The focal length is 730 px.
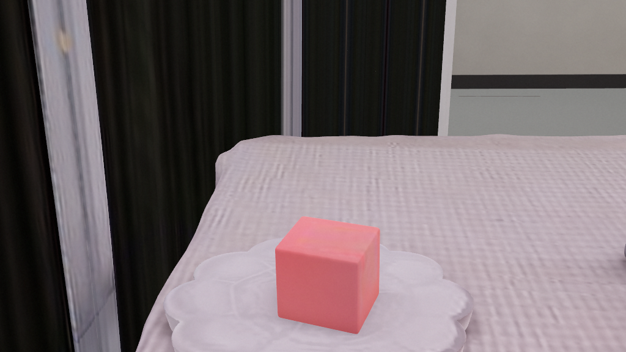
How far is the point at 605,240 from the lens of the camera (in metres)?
0.554

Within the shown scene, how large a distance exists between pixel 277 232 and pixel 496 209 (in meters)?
0.188

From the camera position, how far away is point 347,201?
637mm

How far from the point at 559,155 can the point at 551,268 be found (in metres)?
0.270

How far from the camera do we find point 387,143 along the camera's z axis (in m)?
0.799

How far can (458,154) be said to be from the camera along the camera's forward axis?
757 millimetres

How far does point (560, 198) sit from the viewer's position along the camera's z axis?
63.7 cm

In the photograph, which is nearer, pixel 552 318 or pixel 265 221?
pixel 552 318

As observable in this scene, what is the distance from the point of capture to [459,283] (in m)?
0.492

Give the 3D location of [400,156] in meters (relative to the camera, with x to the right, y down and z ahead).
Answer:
(0.091, -0.021, 0.756)

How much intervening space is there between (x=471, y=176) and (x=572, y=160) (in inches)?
4.76

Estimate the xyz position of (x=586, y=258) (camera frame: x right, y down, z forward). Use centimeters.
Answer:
(19.7, 6.0, 52.4)

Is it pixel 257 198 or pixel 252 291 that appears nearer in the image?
pixel 252 291

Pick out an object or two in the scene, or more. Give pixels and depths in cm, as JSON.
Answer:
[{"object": "red block", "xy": [318, 293], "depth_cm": 40.4}]

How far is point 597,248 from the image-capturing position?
54.1 centimetres

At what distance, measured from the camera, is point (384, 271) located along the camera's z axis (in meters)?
0.474

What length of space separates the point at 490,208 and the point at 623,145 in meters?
0.252

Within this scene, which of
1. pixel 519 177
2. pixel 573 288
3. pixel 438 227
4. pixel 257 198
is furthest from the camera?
pixel 519 177
